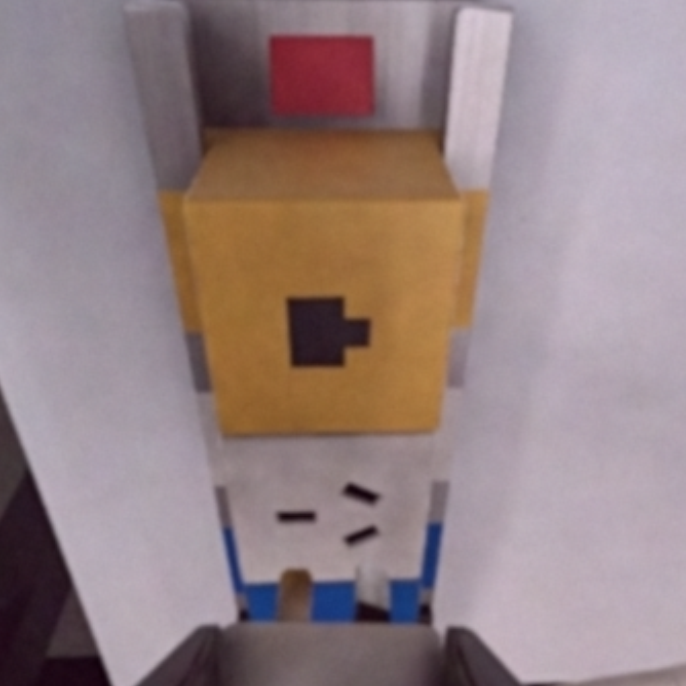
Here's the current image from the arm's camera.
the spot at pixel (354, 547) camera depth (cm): 14.1
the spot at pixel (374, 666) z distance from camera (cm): 8.5
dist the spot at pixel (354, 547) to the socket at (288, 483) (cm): 2.5
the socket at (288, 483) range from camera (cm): 13.1
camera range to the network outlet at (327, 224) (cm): 10.4
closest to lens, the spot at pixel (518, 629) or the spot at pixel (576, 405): spot at pixel (576, 405)
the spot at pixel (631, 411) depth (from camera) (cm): 19.0
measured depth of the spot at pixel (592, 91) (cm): 14.8
